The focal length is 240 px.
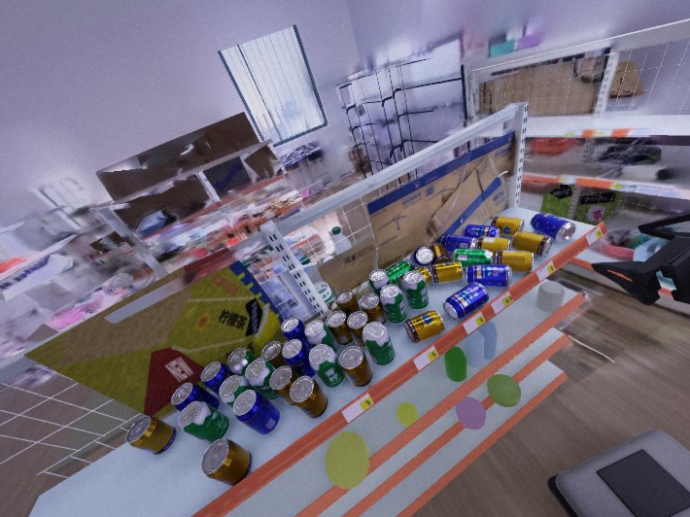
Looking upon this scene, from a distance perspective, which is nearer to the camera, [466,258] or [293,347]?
[293,347]

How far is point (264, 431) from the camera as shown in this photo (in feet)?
1.84

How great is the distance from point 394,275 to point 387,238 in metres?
0.13

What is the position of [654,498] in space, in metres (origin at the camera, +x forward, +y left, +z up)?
(0.723, -1.041, -0.804)

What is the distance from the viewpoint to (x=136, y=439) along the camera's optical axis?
23.06 inches

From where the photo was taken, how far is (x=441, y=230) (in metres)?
0.87

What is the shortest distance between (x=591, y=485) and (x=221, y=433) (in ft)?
4.19

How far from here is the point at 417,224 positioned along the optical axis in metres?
0.80

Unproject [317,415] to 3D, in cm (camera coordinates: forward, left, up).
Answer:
(55.9, 6.2, -37.7)

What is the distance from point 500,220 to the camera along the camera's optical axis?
2.746 feet

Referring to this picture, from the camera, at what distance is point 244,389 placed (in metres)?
0.59

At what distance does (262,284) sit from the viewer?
0.72m

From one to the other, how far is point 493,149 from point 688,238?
63.1cm

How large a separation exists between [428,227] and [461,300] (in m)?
0.31

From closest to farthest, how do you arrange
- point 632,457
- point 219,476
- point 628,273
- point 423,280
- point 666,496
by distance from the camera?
point 628,273
point 219,476
point 423,280
point 666,496
point 632,457

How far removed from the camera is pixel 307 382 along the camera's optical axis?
55.7 centimetres

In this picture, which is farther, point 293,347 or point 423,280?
point 423,280
